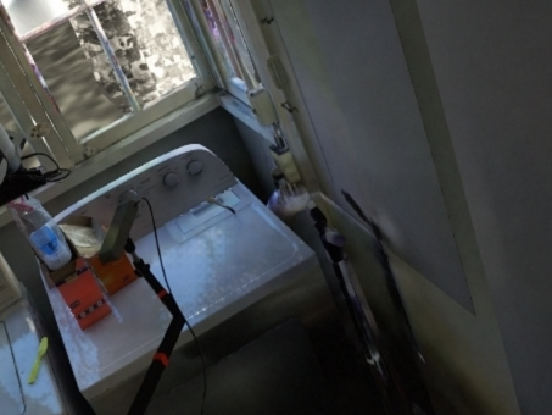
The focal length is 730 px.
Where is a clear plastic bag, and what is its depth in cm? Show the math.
Location: (32, 226)
Edges: (28, 239), (53, 220)
Apparent size = sqrt((53 - 28)^2 + (239 - 220)^2) = 31 px
Actual size: about 8.8 cm
Distance from the camera = focal length * actual size / apparent size = 730 * 8.8 / 31 = 207.2 cm
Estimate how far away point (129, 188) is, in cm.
237.3
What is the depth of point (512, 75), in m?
1.036
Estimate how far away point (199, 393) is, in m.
2.002
